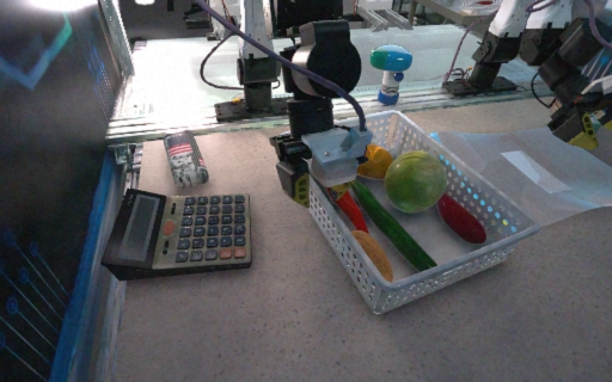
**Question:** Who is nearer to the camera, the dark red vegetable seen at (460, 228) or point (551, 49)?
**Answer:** the dark red vegetable seen at (460, 228)

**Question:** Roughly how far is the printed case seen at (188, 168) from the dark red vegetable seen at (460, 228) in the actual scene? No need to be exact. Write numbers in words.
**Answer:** forty-six centimetres

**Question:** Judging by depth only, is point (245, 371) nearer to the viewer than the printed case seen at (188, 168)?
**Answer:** yep

